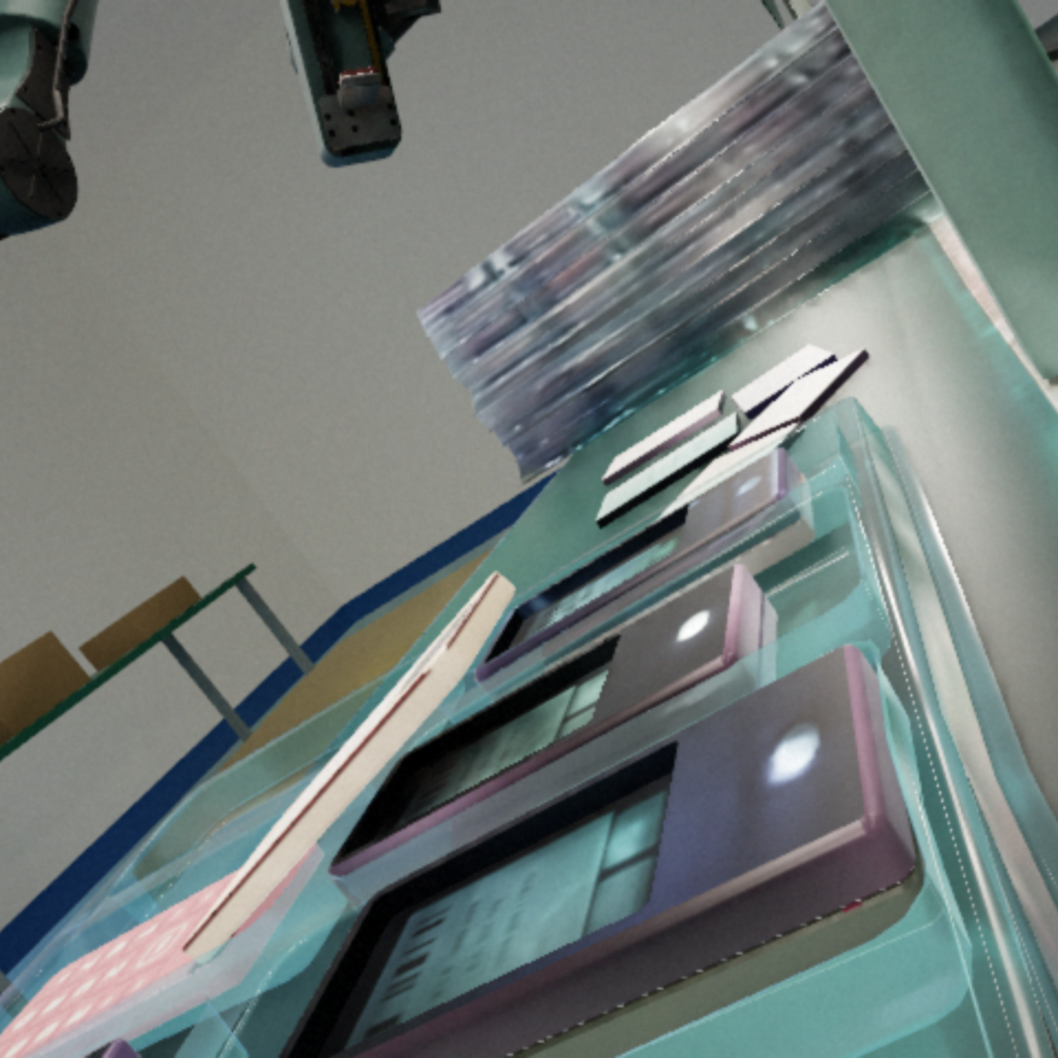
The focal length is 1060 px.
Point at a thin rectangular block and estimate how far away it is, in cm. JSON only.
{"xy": [704, 452], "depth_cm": 46.9}
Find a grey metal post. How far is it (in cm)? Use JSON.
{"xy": [1052, 184], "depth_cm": 26.0}
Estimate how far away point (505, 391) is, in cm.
81.9
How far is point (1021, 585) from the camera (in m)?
0.196
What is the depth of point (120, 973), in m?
0.285
